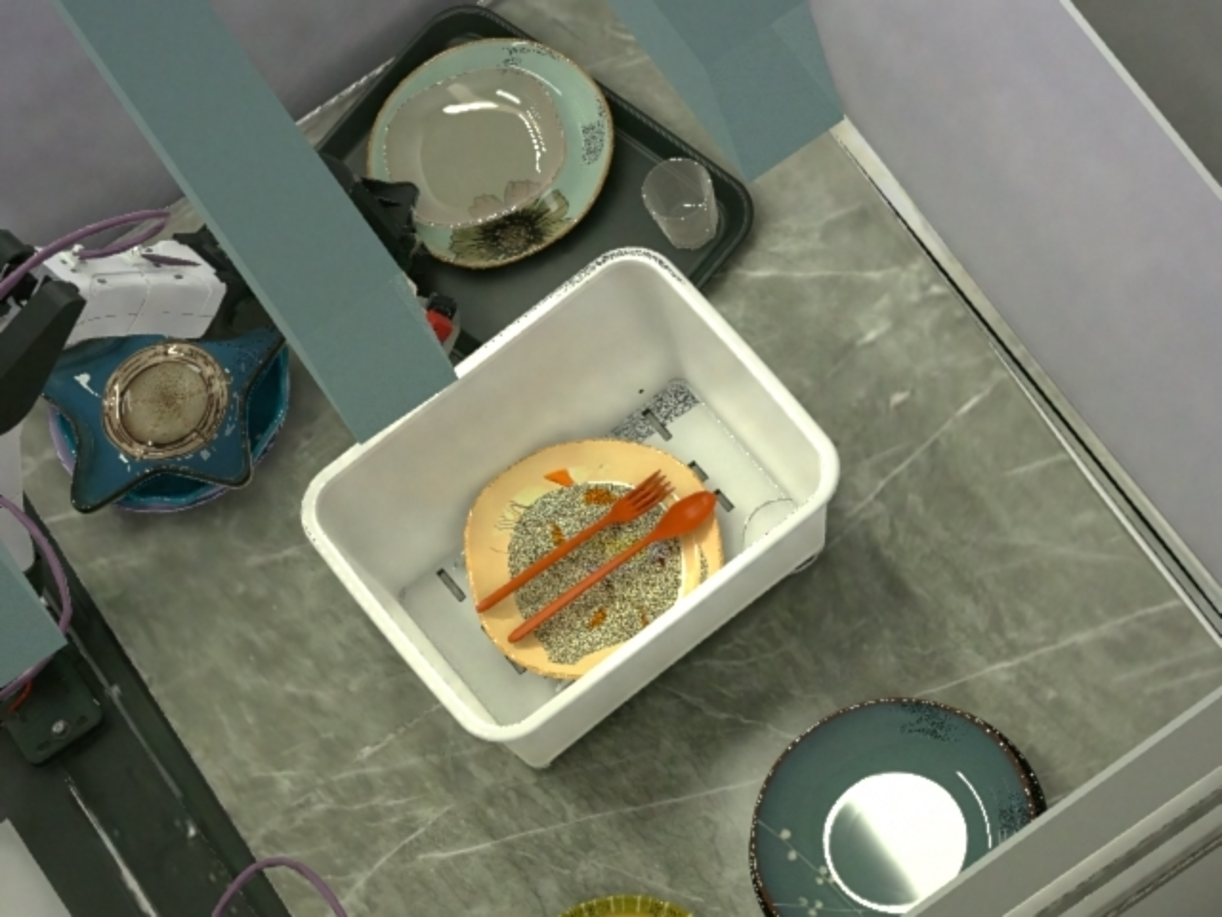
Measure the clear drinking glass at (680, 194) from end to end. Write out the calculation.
Real size ≈ 7.6 cm
Edges: (660, 164), (710, 239)
Apparent size = √((710 - 660)² + (239 - 164)²) = 90 px
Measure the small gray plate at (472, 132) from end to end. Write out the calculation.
Real size ≈ 14.9 cm
Edges: (387, 176), (561, 118)
Apparent size = √((561 - 387)² + (176 - 118)²) = 183 px
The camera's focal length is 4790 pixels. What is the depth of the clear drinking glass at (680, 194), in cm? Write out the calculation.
Depth = focal length · real size / apparent size = 4790 · 7.6 / 90 = 404.5 cm
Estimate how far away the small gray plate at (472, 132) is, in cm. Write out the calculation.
Depth = focal length · real size / apparent size = 4790 · 14.9 / 183 = 390.0 cm
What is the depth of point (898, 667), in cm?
368.7
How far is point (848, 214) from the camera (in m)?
3.852
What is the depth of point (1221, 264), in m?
2.929
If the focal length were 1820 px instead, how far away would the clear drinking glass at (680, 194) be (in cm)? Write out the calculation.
Depth = focal length · real size / apparent size = 1820 · 7.6 / 90 = 153.7 cm
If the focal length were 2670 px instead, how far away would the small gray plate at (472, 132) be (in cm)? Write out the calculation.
Depth = focal length · real size / apparent size = 2670 · 14.9 / 183 = 217.4 cm
